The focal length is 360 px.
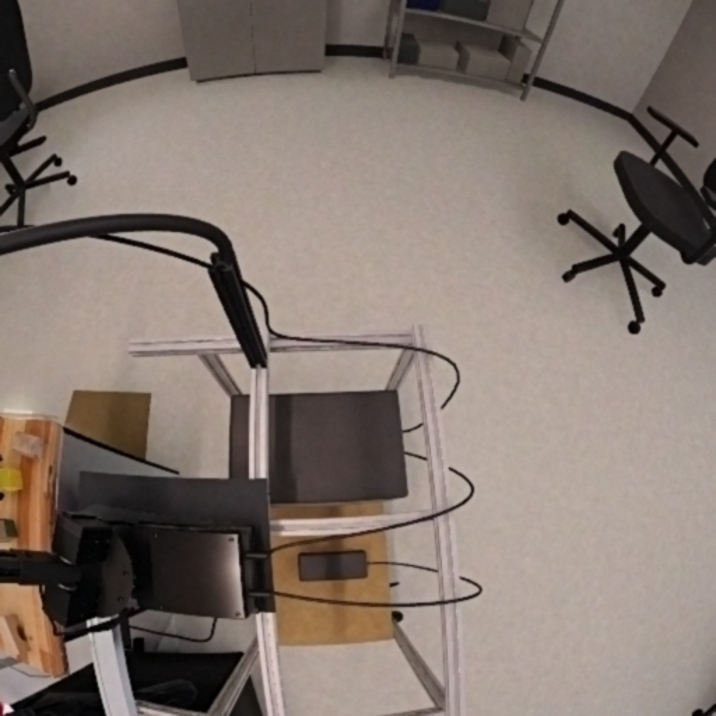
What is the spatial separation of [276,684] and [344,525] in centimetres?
21.5

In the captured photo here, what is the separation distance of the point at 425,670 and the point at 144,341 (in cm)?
66.8

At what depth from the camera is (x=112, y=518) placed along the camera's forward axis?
0.327 metres

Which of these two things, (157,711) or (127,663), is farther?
(127,663)

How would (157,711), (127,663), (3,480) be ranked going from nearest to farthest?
(157,711)
(3,480)
(127,663)

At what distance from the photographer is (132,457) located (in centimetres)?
63.8

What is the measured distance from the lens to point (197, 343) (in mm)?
471

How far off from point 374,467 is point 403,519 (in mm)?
101

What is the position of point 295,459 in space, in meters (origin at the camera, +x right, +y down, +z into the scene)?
(-0.086, 0.139, 0.483)

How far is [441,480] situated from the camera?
1.323ft

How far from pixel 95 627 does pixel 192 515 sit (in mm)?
179

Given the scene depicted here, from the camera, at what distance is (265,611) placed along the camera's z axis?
12.22 inches

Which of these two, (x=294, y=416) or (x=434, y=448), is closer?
(x=434, y=448)

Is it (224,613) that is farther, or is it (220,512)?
(220,512)

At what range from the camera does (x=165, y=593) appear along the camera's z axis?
0.868 ft

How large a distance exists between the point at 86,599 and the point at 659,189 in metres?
1.758

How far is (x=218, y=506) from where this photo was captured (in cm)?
35.2

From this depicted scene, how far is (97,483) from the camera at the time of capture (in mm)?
343

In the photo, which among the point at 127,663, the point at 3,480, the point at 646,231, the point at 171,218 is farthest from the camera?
the point at 646,231

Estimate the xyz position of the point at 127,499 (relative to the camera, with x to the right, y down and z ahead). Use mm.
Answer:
(-266, 164, 341)

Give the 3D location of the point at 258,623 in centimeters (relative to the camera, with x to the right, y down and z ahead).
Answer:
(-10.9, 28.8, 31.3)

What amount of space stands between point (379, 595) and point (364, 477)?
38.8cm

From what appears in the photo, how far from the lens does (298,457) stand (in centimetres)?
48.4
